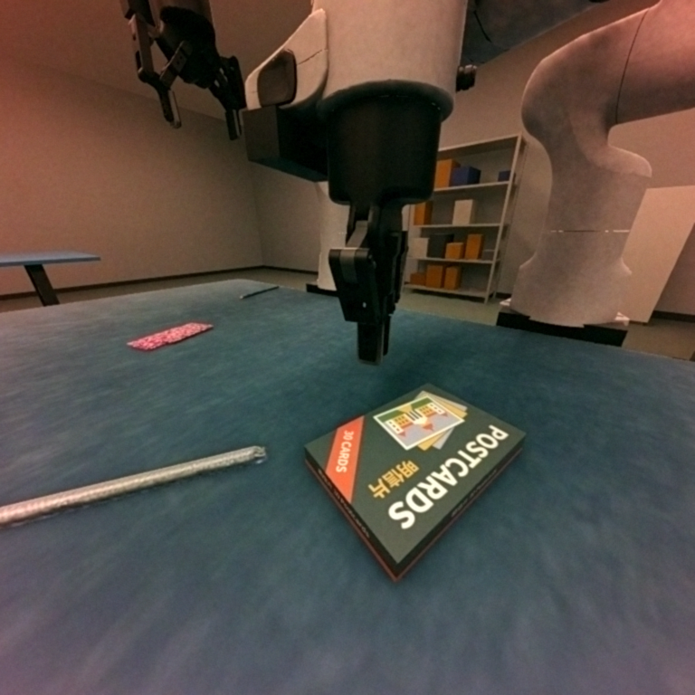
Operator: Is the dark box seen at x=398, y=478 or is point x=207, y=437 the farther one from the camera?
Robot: Point x=207, y=437 sits farther back.
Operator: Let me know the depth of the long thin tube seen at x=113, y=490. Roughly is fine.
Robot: I'd estimate 17 centimetres.
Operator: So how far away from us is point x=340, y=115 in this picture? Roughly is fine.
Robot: Estimated at 15 centimetres.
